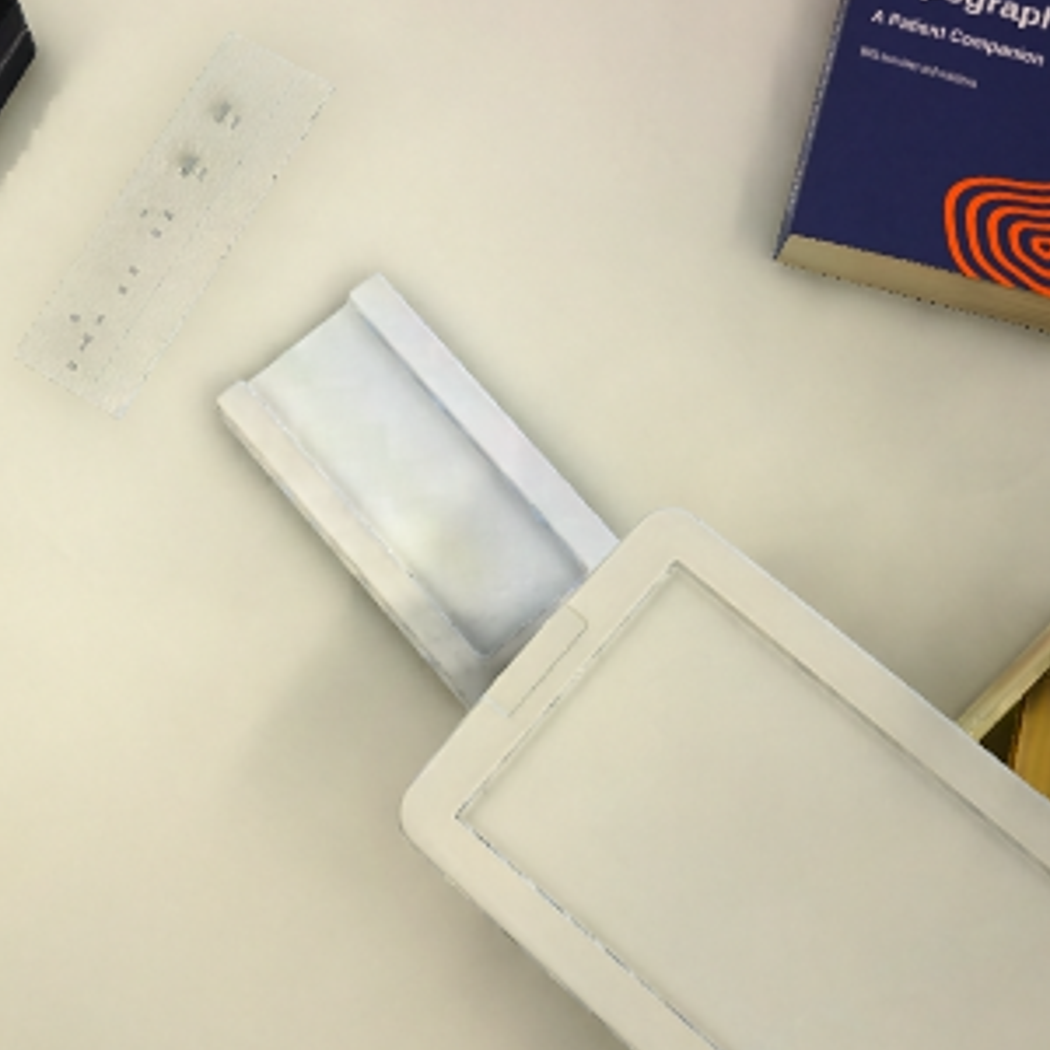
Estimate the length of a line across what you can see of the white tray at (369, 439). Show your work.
Physical size ≈ 11.7 cm
Edges: (339, 556), (507, 414)
Apparent size = sqrt((507 - 339)^2 + (556 - 414)^2) = 220 px
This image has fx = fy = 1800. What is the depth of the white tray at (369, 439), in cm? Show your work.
Distance from the camera = focal length * physical size / apparent size = 1800 * 11.7 / 220 = 95.7 cm
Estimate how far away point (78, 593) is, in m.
0.97
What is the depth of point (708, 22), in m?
1.03
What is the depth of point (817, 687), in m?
0.82
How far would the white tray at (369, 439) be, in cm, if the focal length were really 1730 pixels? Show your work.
Distance from the camera = focal length * physical size / apparent size = 1730 * 11.7 / 220 = 92.0 cm
